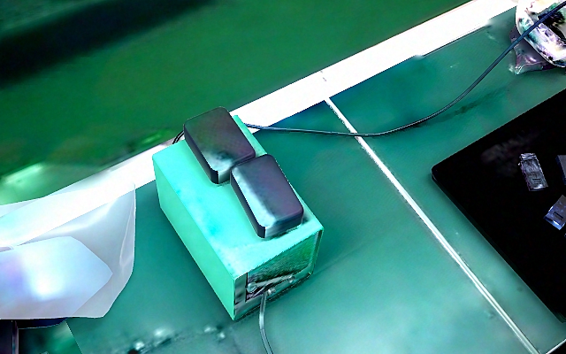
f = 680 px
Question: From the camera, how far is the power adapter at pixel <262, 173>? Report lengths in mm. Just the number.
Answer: 536

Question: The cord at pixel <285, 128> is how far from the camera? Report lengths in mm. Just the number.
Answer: 703

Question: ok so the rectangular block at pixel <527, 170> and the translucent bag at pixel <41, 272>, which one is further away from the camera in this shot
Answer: rectangular block

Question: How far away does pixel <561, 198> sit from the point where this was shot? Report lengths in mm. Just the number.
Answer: 671

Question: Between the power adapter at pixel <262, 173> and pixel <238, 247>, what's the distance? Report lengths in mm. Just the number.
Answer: 61

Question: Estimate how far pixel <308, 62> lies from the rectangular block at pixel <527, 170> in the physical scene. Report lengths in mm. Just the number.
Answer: 263

